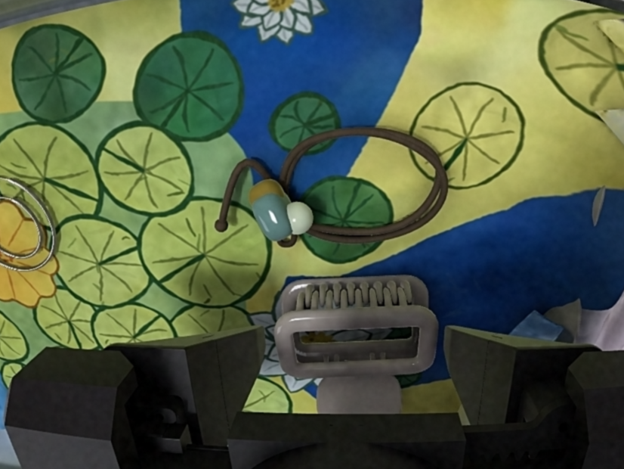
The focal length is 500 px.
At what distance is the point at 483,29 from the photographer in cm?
14.9

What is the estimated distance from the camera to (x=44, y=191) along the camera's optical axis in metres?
0.19

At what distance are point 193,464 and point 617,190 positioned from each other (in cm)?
15.5

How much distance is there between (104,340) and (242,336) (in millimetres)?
102

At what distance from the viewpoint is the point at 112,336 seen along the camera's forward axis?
0.760 ft

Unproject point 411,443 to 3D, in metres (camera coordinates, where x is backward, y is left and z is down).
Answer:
(-0.091, -0.019, 0.041)

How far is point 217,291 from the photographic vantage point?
0.22 meters

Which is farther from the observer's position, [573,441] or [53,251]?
[53,251]

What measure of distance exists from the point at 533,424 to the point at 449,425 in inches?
1.16

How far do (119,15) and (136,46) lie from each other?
13 mm

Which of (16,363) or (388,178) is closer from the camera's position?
(388,178)

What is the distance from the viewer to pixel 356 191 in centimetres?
18.8

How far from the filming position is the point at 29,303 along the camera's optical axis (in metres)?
0.22

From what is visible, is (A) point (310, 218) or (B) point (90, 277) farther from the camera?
(B) point (90, 277)

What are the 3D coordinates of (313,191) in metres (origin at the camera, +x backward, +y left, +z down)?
(-0.189, -0.001, -0.016)

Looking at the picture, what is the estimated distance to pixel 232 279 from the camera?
212 millimetres

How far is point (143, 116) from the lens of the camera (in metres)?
0.17
